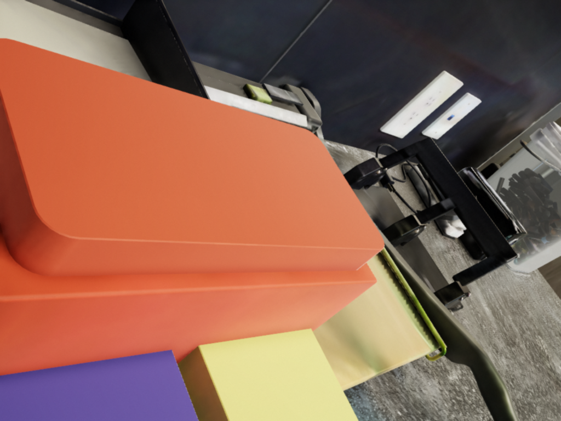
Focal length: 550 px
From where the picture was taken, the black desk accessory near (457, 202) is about 79.8cm away.
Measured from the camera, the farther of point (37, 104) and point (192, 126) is point (192, 126).
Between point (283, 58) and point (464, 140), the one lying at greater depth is point (464, 140).
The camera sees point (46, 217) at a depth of 14.6cm.
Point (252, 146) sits 25.2cm from the camera.
